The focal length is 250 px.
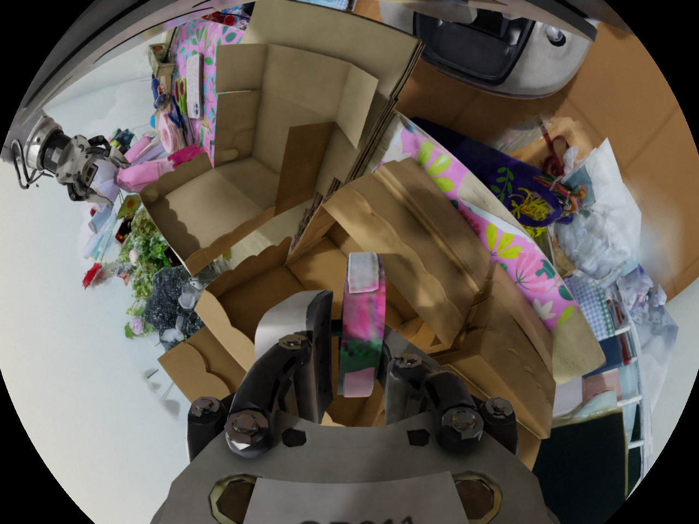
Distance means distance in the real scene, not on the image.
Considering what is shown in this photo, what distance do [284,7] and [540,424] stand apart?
530 mm

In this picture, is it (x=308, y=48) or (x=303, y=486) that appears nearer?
(x=303, y=486)

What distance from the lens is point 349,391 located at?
0.103m

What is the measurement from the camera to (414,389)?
0.062 metres

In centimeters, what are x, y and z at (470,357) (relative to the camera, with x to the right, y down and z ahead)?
(8.3, 6.6, 15.1)

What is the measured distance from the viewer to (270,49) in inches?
9.23

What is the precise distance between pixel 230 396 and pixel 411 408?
0.056 meters

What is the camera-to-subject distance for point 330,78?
0.732 ft

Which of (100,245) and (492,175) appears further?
(492,175)

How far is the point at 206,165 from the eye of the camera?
30.3cm

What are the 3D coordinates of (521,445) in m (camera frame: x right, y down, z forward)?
(0.145, 0.155, 0.136)

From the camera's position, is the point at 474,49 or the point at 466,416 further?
the point at 474,49

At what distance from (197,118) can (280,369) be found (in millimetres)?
590

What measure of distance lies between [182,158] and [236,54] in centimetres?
32.2

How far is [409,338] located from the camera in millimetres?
238

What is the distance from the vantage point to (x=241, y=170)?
0.331 meters

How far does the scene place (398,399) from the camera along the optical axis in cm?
7.2
